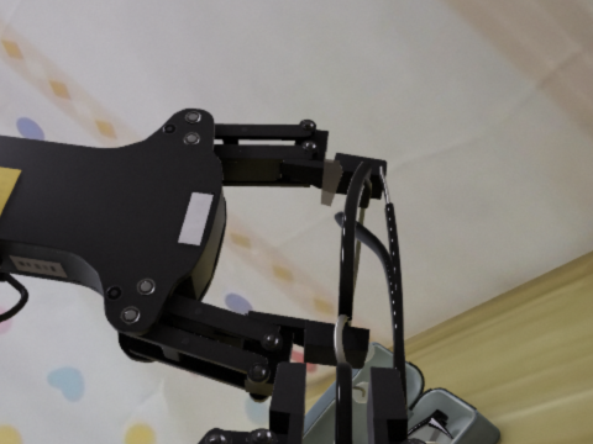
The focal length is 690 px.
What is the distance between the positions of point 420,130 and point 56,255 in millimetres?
337

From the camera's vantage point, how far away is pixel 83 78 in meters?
0.588

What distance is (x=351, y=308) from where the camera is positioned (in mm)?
207

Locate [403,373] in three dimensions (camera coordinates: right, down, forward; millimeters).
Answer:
(29, 42, 192)

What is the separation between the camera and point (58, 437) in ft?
2.287

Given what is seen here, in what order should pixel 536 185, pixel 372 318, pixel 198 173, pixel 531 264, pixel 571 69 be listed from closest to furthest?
pixel 198 173, pixel 571 69, pixel 536 185, pixel 531 264, pixel 372 318

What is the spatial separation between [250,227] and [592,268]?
29.4 centimetres

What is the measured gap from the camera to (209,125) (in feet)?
0.811

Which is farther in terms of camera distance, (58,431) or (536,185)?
(58,431)

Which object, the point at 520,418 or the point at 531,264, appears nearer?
the point at 520,418

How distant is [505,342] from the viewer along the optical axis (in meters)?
0.500

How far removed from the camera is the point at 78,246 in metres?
0.219

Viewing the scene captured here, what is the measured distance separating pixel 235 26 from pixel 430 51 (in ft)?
0.469

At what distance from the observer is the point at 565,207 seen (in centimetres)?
49.9

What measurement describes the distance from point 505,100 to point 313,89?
0.453ft

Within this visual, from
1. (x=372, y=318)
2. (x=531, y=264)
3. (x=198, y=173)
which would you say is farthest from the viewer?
(x=372, y=318)

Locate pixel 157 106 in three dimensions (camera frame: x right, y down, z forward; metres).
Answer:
(-0.120, -0.100, 0.587)

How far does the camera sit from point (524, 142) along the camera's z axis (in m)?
0.473

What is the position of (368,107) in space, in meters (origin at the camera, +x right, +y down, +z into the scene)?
(0.053, -0.084, 0.504)

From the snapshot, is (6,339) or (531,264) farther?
(6,339)

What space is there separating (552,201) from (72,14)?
0.405m

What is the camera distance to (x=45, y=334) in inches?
26.76

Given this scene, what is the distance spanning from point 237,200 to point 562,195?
274mm
